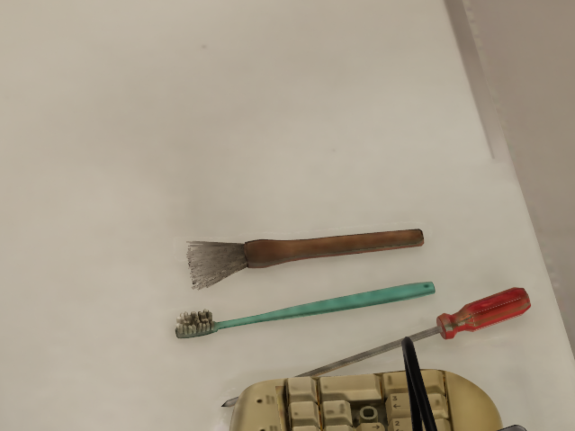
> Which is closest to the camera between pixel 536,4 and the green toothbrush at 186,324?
green toothbrush at 186,324
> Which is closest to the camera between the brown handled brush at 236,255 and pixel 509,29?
brown handled brush at 236,255
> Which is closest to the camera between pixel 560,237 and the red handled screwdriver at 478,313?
red handled screwdriver at 478,313
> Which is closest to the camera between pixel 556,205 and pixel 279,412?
pixel 279,412
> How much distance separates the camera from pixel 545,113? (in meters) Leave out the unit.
2.92
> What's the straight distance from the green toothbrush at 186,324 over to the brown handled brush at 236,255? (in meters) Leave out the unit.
0.07
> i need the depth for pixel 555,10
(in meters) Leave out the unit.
3.01
